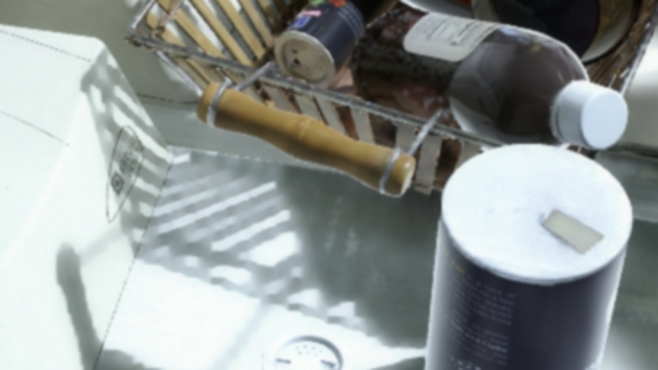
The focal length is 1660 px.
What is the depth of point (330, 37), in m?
0.94
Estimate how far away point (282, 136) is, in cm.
77.4
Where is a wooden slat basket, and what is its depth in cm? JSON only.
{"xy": [358, 154], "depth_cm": 76.5}
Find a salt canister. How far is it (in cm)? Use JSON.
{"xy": [514, 344], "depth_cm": 74.7}
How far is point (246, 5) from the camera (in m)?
0.96
